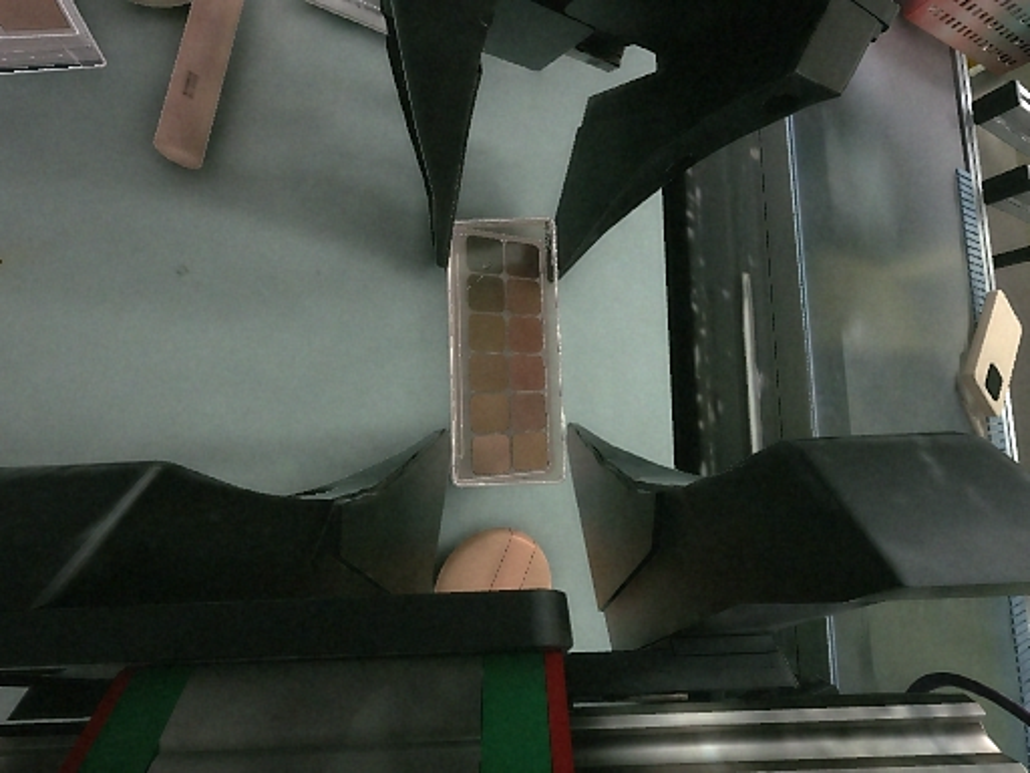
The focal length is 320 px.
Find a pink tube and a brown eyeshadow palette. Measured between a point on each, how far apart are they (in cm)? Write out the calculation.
Pink tube: pixel (192, 109), depth ≈ 12.3 cm
Brown eyeshadow palette: pixel (516, 280), depth ≈ 15.2 cm
Offset in the image plane ≈ 13.5 cm
Depth offset = 15.2 - 12.3 = 2.9 cm
Total distance = √(offset in the image plane² + depth offset²) = √(13.5² + 2.9²) = 13.8 cm
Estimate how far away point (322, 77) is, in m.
0.151
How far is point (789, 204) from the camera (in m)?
0.268
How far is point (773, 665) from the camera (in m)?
0.057
